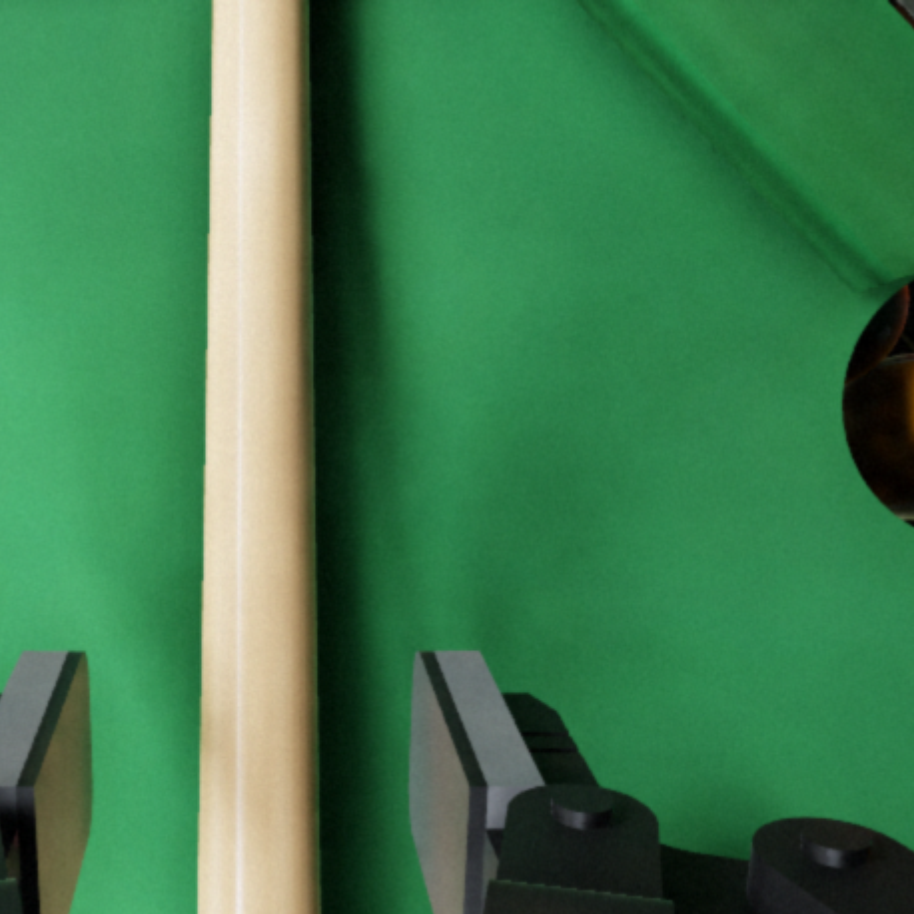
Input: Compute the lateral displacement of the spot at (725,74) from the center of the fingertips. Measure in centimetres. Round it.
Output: 5 cm right
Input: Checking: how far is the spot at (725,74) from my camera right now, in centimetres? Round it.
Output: around 17 cm
